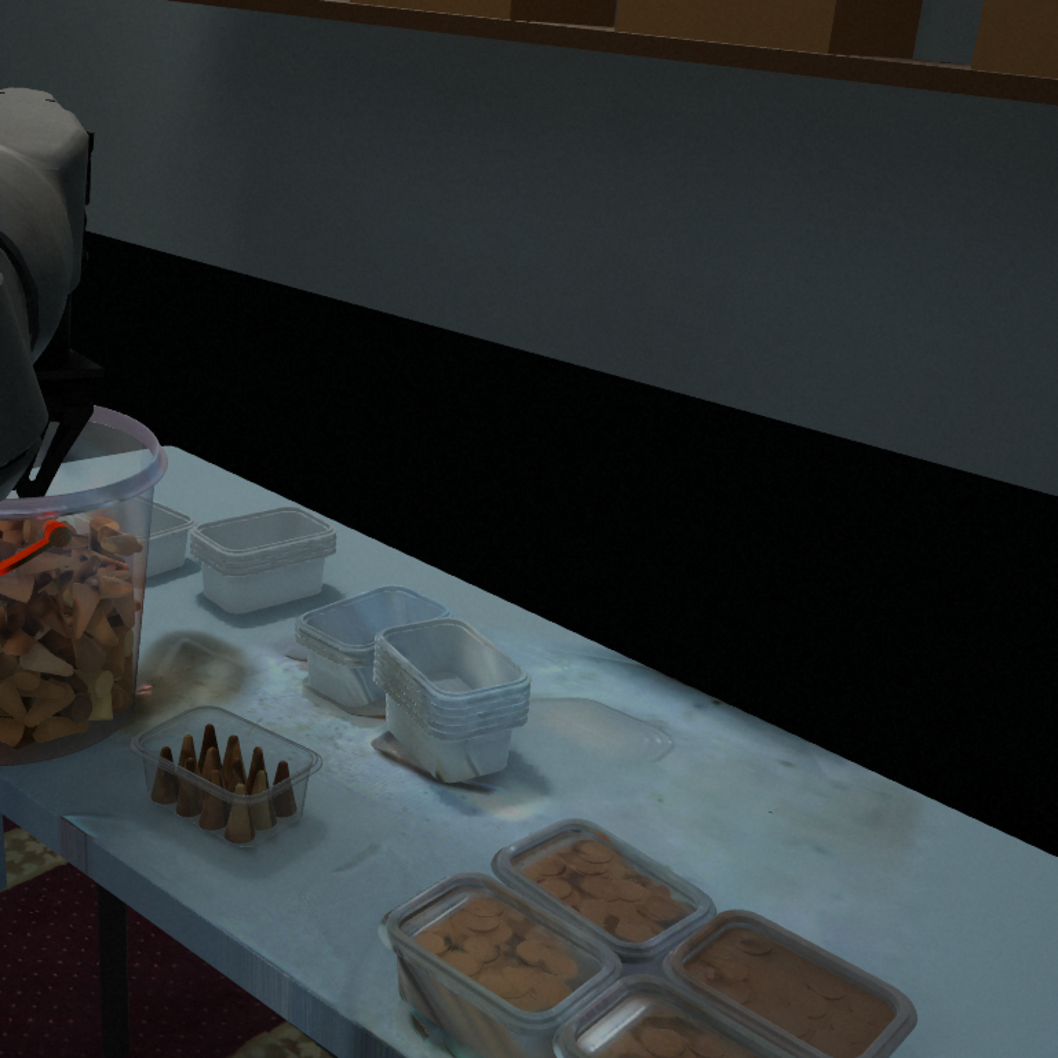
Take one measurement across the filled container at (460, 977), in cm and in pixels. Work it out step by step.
Physical size ~ 7.9 cm
Edges: (445, 1029), (534, 902)
Apparent size = sqrt((534 - 445)**2 + (1029 - 902)**2) = 155 px
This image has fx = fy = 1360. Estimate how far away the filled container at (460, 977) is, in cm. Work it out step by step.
Distance from the camera = focal length * physical size / apparent size = 1360 * 7.9 / 155 = 69.3 cm
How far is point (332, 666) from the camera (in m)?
0.994
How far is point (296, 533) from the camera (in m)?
1.199
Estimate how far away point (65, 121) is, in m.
0.774
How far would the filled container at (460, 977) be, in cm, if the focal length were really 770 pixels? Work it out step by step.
Distance from the camera = focal length * physical size / apparent size = 770 * 7.9 / 155 = 39.2 cm
